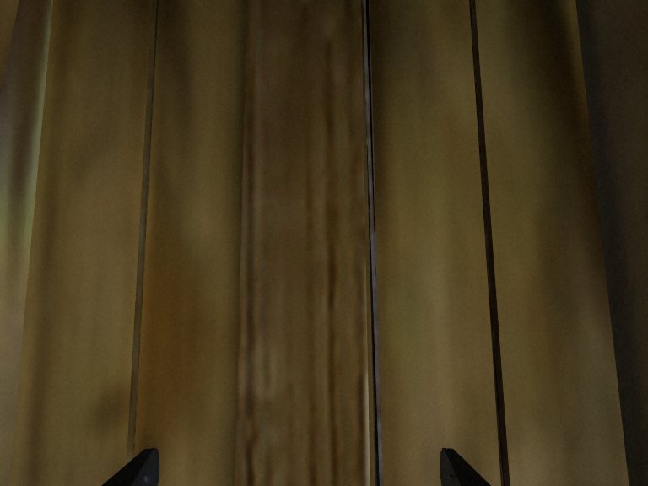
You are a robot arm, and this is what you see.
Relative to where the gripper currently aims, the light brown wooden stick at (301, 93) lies zero centimetres to the left and six centimetres up.
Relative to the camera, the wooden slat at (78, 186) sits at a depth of eighteen centimetres.
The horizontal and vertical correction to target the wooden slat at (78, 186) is seven centimetres to the left and four centimetres up.
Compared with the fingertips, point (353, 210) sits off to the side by one centimetre to the right.
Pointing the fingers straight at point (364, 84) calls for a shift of two centimetres to the right and six centimetres up.
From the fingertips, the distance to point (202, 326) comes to seven centimetres.
